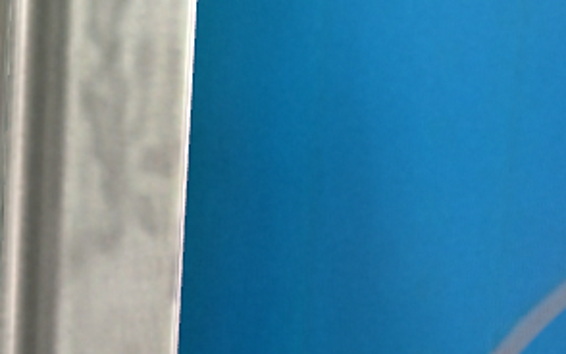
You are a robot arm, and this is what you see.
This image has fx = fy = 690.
| nearer to lens (the surface at (54, 268) / the surface at (301, 122)) | The surface at (54, 268). |
| distance from camera to the surface at (293, 131) | 0.169 metres. |
| the surface at (322, 351) depth from viewpoint | 0.173 metres. |
| camera proximity the surface at (70, 45) vs the surface at (411, 218) | The surface at (70, 45). |
| measured depth of the surface at (407, 68) | 0.184 metres. |
